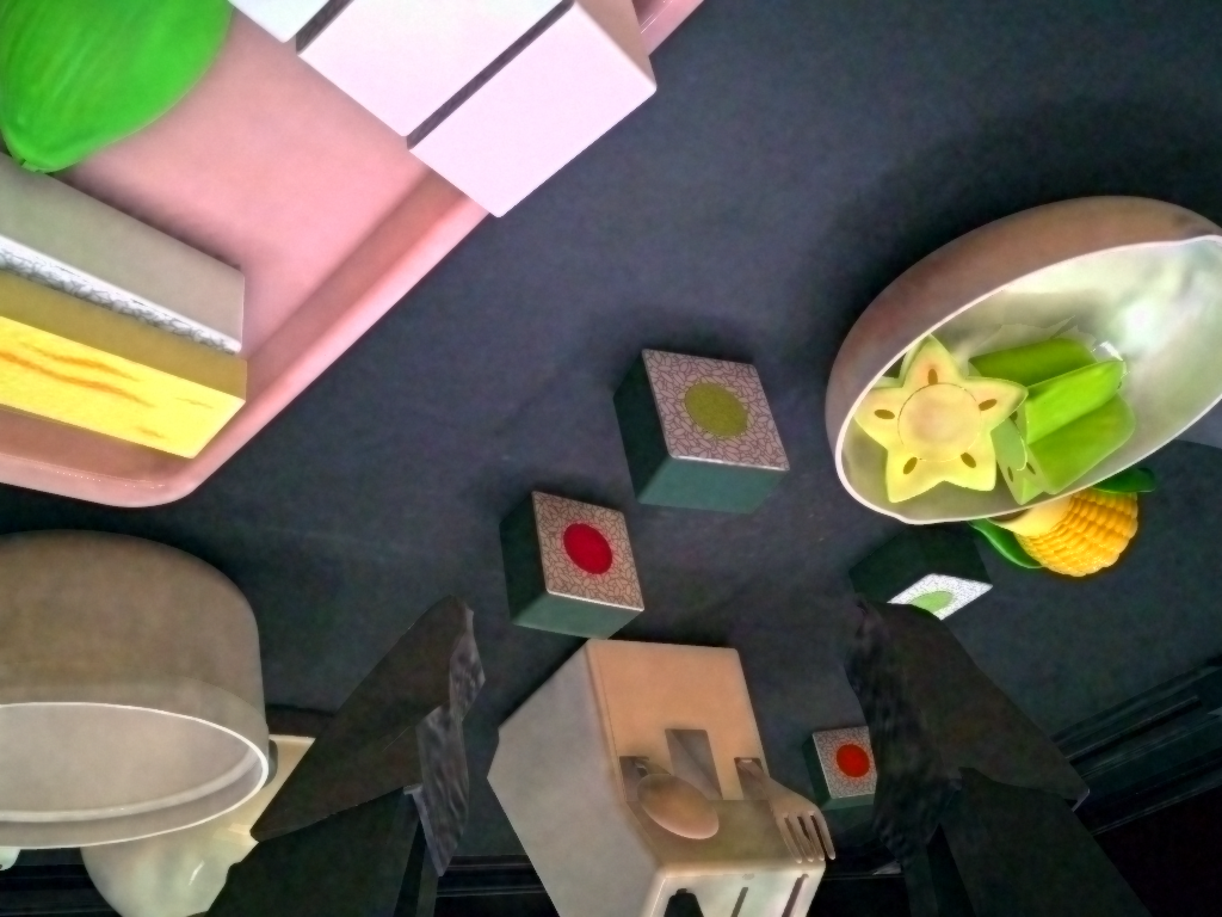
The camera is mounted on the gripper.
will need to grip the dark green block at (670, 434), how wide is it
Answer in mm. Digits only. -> 44
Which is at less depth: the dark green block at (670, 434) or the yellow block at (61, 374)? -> yellow block
